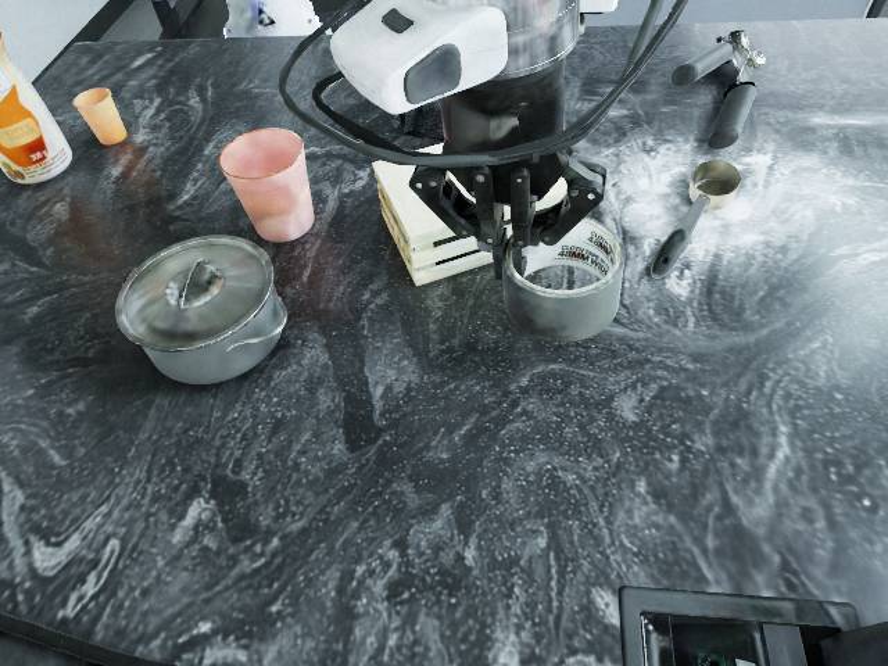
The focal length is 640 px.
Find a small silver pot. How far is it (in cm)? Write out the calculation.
Pixel: (260, 330)
Edges: (164, 374), (287, 314)
Size in pixels = √((287 - 164)² + (374 - 314)²) = 137 px
Actual size ≈ 10.9 cm
Distance from the camera = focal length × actual size / size in pixels = 640 × 10.9 / 137 = 50.9 cm
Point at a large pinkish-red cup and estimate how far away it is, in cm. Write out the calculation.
Pixel: (264, 197)
Edges: (257, 130), (274, 241)
Size in pixels = √((274 - 257)² + (241 - 130)²) = 112 px
Actual size ≈ 10.2 cm
Distance from the camera = focal length × actual size / size in pixels = 640 × 10.2 / 112 = 58.3 cm
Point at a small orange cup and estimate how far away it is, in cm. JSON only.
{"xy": [107, 131], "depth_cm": 73.3}
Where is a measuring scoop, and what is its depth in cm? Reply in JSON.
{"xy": [720, 178], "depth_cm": 60.3}
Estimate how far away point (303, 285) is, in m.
0.576
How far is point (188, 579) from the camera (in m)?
0.414
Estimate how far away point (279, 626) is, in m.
0.391
